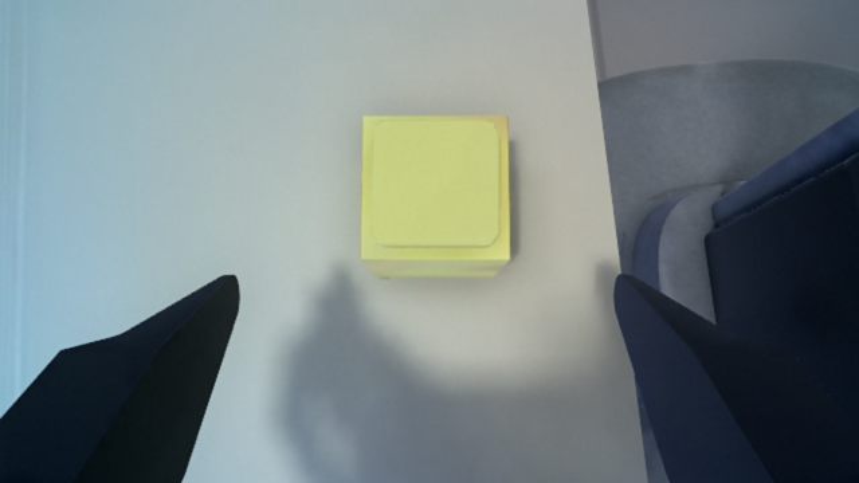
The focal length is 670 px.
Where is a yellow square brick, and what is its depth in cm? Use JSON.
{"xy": [408, 161], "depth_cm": 13.8}
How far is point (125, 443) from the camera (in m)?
0.073
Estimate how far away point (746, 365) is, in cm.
8.0
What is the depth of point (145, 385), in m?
0.078
